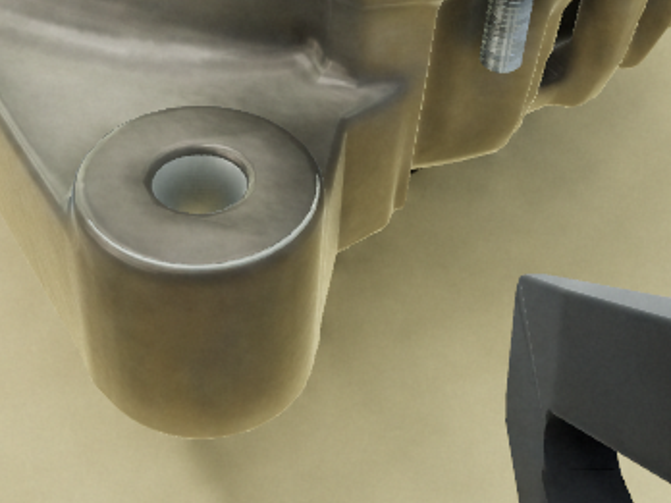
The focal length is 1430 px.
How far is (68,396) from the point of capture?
0.650ft

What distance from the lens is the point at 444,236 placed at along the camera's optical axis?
0.734 ft

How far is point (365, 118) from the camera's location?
0.510 ft

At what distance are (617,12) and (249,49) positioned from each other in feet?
0.158

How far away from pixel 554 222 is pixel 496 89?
2.33 inches

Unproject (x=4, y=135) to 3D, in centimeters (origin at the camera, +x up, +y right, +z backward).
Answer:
(1.2, -3.5, -15.1)

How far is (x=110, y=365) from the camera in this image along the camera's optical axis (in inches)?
5.78

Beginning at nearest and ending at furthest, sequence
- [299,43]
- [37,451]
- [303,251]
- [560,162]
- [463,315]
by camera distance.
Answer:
[303,251]
[299,43]
[37,451]
[463,315]
[560,162]

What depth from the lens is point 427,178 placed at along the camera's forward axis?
9.16 inches

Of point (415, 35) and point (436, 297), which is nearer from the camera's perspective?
point (415, 35)

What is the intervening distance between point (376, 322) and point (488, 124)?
0.045m

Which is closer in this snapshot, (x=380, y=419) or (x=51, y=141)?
(x=51, y=141)

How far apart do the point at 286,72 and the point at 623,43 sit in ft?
0.160

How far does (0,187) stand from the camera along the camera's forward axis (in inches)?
6.44

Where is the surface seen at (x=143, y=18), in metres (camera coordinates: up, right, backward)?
(0.026, -0.021, -0.158)

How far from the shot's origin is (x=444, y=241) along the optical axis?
8.78 inches

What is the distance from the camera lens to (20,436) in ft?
0.632
